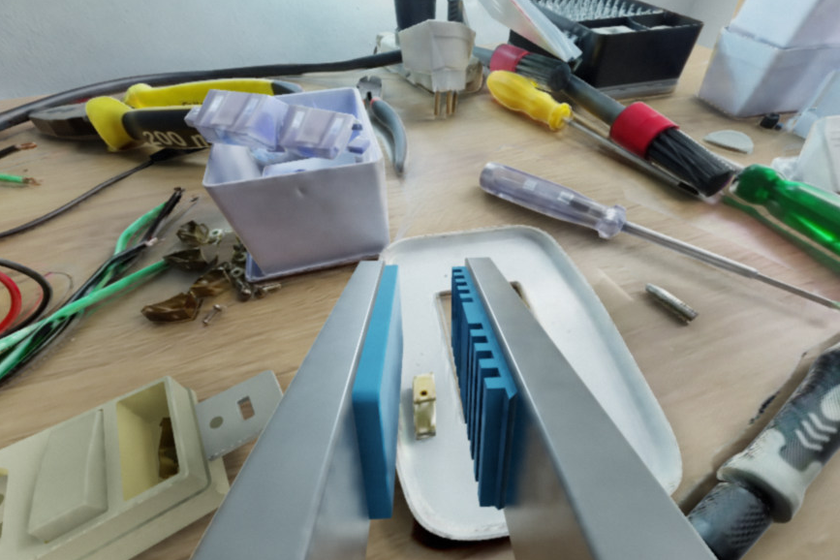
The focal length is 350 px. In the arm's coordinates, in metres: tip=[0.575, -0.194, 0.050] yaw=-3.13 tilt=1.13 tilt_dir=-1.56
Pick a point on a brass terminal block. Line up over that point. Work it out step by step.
Brass terminal block: pixel (425, 408)
Spot straight below the gripper: (429, 389)
Gap right in the picture ≈ -0.001 m
Gap up in the picture ≈ -0.006 m
Picture right, in the arm's axes = (cos(yaw), sin(yaw)) = (cos(-3.13), sin(-3.13)) = (-1.000, -0.012)
Picture up, in the arm's axes = (-sin(yaw), cos(yaw)) = (0.012, -1.000)
Move = gap right × picture right + gap up × picture up = -0.001 × (-1.000, -0.012) + (-0.006) × (0.012, -1.000) = (0.001, 0.006) m
New position = tip + move = (0.575, -0.194) + (0.001, 0.006) = (0.576, -0.188) m
Distance to move = √(0.001² + 0.006²) = 0.006 m
Lined up before moving (within 0.02 m)? 0.006 < 0.02, so yes
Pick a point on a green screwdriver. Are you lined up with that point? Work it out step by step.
Green screwdriver: pixel (813, 212)
Spot straight below the gripper: (429, 389)
Gap right in the picture ≈ 0.185 m
Gap up in the picture ≈ 0.079 m
Picture right, in the arm's axes = (cos(yaw), sin(yaw)) = (cos(-3.13), sin(-3.13)) = (-1.000, -0.012)
Picture up, in the arm's axes = (-sin(yaw), cos(yaw)) = (0.012, -1.000)
Move = gap right × picture right + gap up × picture up = 0.185 × (-1.000, -0.012) + 0.079 × (0.012, -1.000) = (-0.184, -0.081) m
New position = tip + move = (0.575, -0.194) + (-0.184, -0.081) = (0.391, -0.275) m
Distance to move = √((-0.184)² + (-0.081)²) = 0.201 m
Lined up (within 0.02 m)? 0.201 ≥ 0.02, so no
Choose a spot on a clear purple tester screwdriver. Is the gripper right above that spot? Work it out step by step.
Clear purple tester screwdriver: pixel (526, 194)
Spot straight below the gripper: (429, 389)
Gap right in the picture ≈ 0.057 m
Gap up in the picture ≈ 0.112 m
Picture right, in the arm's axes = (cos(yaw), sin(yaw)) = (cos(-3.13), sin(-3.13)) = (-1.000, -0.012)
Picture up, in the arm's axes = (-sin(yaw), cos(yaw)) = (0.012, -1.000)
Move = gap right × picture right + gap up × picture up = 0.057 × (-1.000, -0.012) + 0.112 × (0.012, -1.000) = (-0.056, -0.113) m
New position = tip + move = (0.575, -0.194) + (-0.056, -0.113) = (0.519, -0.307) m
Distance to move = √((-0.056)² + (-0.113)²) = 0.126 m
Lined up (within 0.02 m)? 0.126 ≥ 0.02, so no
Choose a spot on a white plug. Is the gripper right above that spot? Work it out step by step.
White plug: pixel (438, 54)
Spot straight below the gripper: (429, 389)
Gap right in the picture ≈ 0.018 m
Gap up in the picture ≈ 0.251 m
Picture right, in the arm's axes = (cos(yaw), sin(yaw)) = (cos(-3.13), sin(-3.13)) = (-1.000, -0.012)
Picture up, in the arm's axes = (-sin(yaw), cos(yaw)) = (0.012, -1.000)
Move = gap right × picture right + gap up × picture up = 0.018 × (-1.000, -0.012) + 0.251 × (0.012, -1.000) = (-0.015, -0.251) m
New position = tip + move = (0.575, -0.194) + (-0.015, -0.251) = (0.560, -0.445) m
Distance to move = √((-0.015)² + (-0.251)²) = 0.251 m
Lined up (within 0.02 m)? 0.251 ≥ 0.02, so no
